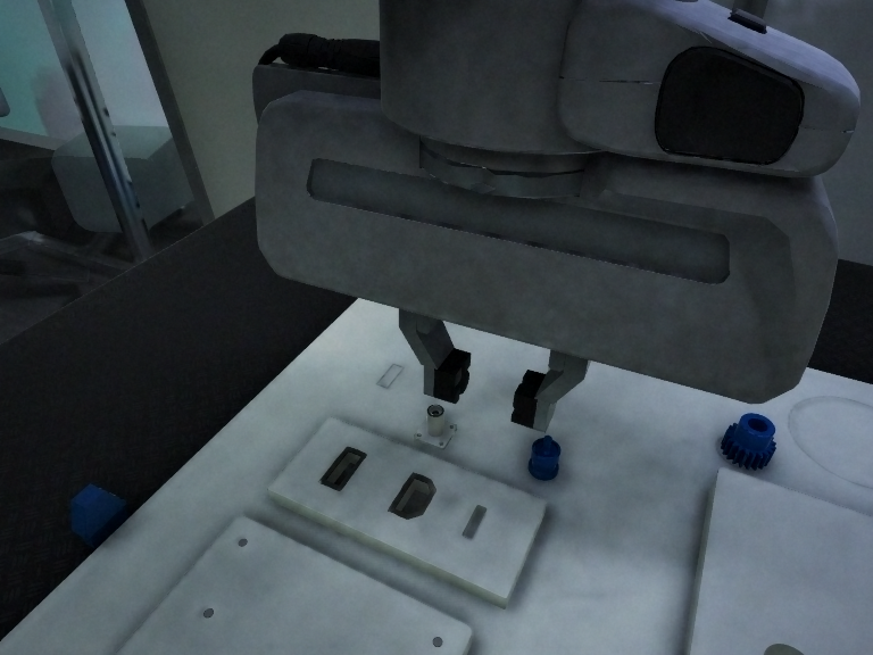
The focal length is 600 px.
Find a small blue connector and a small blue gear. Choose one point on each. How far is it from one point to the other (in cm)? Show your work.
Small blue connector: at (545, 457), depth ≈ 27.3 cm
Small blue gear: at (758, 442), depth ≈ 27.8 cm
Difference in the image plane ≈ 10.1 cm
Depth difference = 27.8 − 27.3 = 0.5 cm
Straight-line distance = √(difference in the image plane² + depth difference²) = √(10.1² + 0.5²) = 10.1 cm
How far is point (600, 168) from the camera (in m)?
0.166
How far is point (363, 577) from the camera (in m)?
0.234
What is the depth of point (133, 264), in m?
1.794
